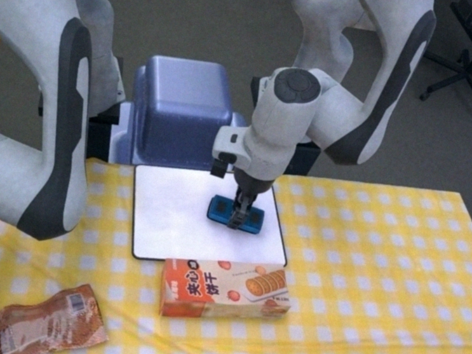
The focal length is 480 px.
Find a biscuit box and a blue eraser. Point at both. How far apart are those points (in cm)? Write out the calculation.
Biscuit box: at (255, 295), depth ≈ 82.8 cm
Blue eraser: at (220, 214), depth ≈ 94.7 cm
Difference across the image ≈ 14.9 cm
Depth difference = 94.7 − 82.8 = 11.9 cm
Total distance = √(difference across the image² + depth difference²) = √(14.9² + 11.9²) = 19.1 cm
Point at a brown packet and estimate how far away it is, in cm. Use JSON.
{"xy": [74, 309], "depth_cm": 78.3}
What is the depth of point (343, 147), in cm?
73.9
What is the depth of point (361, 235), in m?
1.03
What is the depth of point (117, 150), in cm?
147.8
